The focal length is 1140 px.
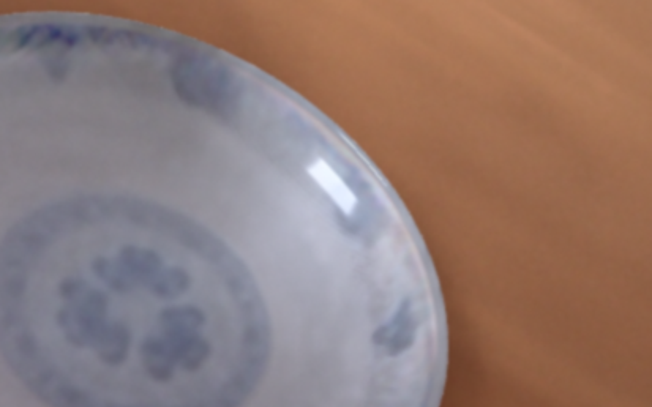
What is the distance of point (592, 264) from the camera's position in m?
0.511

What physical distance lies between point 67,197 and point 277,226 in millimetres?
77

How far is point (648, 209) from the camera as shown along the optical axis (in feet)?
1.833

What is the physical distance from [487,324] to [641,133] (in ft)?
0.650

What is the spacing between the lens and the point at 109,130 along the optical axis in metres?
0.413

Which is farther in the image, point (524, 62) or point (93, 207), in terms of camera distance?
point (524, 62)

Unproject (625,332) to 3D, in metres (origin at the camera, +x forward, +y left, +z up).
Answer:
(0.491, -0.130, -0.056)

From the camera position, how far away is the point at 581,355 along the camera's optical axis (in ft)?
1.536

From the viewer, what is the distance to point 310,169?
1.400 ft

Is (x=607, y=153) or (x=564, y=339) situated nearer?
(x=564, y=339)

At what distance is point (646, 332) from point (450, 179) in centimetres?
10.9

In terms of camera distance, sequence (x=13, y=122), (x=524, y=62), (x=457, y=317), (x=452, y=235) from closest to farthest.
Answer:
(x=13, y=122), (x=457, y=317), (x=452, y=235), (x=524, y=62)

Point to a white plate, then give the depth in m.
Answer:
(76,363), 0.351 m

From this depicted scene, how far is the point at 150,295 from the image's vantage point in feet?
1.246

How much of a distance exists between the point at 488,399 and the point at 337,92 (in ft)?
0.517

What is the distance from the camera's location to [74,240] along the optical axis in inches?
14.99

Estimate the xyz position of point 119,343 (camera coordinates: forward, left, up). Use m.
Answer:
(0.362, 0.066, -0.044)

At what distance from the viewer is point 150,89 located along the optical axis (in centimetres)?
42.0
